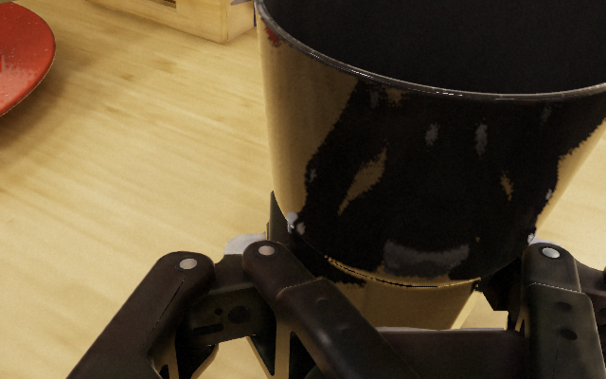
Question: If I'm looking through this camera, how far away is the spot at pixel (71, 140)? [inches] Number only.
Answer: 11

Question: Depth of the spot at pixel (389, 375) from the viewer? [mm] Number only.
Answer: 79

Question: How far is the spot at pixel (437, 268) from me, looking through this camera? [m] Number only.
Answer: 0.10

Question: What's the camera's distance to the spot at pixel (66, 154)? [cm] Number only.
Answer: 27

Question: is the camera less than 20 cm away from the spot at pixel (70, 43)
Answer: No

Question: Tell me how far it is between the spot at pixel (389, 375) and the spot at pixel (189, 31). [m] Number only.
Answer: 0.37

